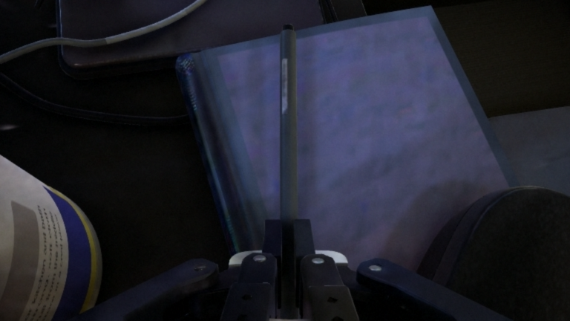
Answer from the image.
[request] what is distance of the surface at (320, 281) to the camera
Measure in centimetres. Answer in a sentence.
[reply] The surface at (320, 281) sits 13.4cm from the camera.
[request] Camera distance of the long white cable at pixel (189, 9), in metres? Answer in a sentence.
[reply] From the lens, the long white cable at pixel (189, 9) is about 0.296m away.
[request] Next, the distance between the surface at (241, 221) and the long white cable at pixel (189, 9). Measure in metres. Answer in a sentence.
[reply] As the crow flies, the surface at (241, 221) to the long white cable at pixel (189, 9) is 0.158m.
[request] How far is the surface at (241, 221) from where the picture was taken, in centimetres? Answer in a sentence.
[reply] The distance from the camera to the surface at (241, 221) is 22.3cm.
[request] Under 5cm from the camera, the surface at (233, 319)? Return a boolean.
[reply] false
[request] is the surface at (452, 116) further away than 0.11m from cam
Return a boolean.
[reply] true
